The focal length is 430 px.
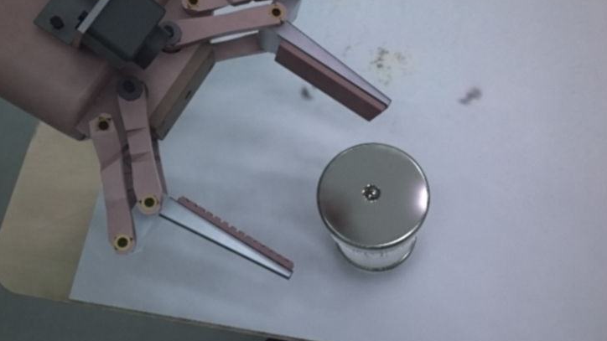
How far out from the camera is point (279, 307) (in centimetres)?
23.2

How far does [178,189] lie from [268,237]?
0.066 metres

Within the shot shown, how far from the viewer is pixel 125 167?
0.650ft

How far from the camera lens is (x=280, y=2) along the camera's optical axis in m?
0.198

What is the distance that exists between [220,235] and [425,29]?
18.6 cm

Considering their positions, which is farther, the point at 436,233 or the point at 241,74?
the point at 241,74

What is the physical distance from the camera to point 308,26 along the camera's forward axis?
291mm

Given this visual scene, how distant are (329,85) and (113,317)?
0.903m

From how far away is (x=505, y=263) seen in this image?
221 mm

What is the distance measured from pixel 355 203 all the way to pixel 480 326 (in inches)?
4.16

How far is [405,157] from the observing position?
16.7cm

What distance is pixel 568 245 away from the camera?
0.720 ft

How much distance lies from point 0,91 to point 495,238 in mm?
236

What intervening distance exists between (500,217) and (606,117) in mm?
81

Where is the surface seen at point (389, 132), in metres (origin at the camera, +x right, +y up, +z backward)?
(0.050, 0.022, -0.256)

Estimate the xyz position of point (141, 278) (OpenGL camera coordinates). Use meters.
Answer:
(-0.095, -0.063, -0.251)

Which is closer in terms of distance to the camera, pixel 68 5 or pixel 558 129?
pixel 68 5

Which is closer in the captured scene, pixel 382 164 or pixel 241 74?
pixel 382 164

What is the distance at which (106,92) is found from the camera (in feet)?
0.584

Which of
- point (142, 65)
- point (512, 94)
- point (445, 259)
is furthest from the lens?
point (512, 94)

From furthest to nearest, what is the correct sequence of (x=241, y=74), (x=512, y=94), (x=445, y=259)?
(x=241, y=74) → (x=512, y=94) → (x=445, y=259)

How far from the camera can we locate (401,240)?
15.7 cm

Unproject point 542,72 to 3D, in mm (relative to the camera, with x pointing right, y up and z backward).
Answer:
(137, 56, -253)
